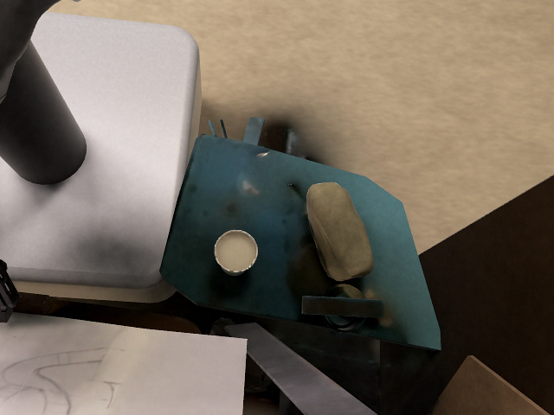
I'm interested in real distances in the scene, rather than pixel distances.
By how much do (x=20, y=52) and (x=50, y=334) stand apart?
1.062ft

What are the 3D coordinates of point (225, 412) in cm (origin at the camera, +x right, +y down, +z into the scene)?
(-5.3, 21.2, 55.2)

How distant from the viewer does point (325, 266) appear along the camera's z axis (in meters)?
0.815

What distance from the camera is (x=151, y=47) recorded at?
1.013m

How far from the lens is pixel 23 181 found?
0.911m

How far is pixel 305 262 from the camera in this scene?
0.842 m

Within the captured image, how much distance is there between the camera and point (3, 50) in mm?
447

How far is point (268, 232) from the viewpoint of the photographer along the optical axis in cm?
85.0

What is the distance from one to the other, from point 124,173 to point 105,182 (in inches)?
1.42

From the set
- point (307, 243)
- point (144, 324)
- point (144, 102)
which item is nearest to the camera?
point (144, 324)

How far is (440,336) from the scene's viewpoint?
32.64 inches

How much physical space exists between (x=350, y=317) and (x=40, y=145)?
1.727ft

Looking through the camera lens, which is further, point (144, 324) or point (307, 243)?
point (307, 243)

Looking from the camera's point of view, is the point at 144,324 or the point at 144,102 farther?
the point at 144,102

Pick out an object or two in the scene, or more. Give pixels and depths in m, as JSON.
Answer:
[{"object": "long grey strip", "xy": [300, 379], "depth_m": 0.522}, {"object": "tan lumpy block", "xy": [334, 210], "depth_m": 0.788}, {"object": "dark flat bar", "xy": [324, 307], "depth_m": 0.786}]

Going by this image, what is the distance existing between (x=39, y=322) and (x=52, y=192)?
336 millimetres

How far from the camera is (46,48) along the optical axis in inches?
38.97

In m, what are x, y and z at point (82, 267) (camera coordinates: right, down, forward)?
(-0.319, 0.099, 0.879)
